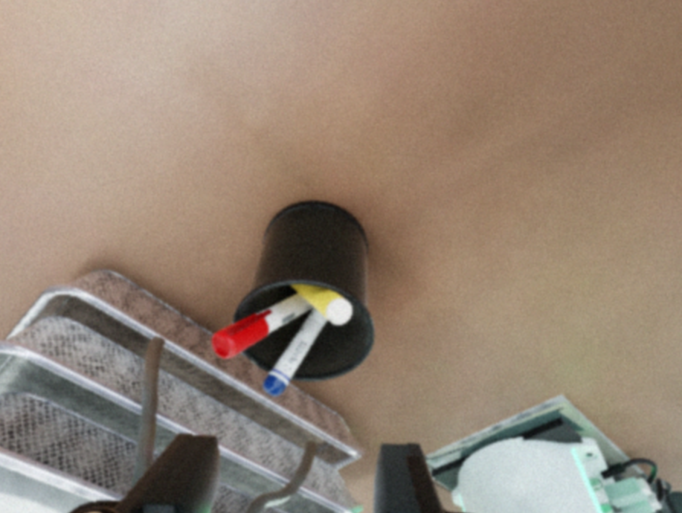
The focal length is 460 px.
Between the red capped pen located at 276,318 and the point at 180,208, the lens is nearest to the red capped pen located at 276,318.
Between the red capped pen located at 276,318 and the blue capped white marker located at 276,377, the distance is 0.039 m.
Looking through the camera, the point at 150,449 is about 0.272 m away.
Along the camera's viewing axis, the blue capped white marker located at 276,377 is 0.292 m out.
The distance between the camera and the point at 225,96 comes out to 0.305 m.
The distance between the lens and the point at 554,300 is 0.390 m.
The scene depth at the point at 73,122 is 0.319 m.
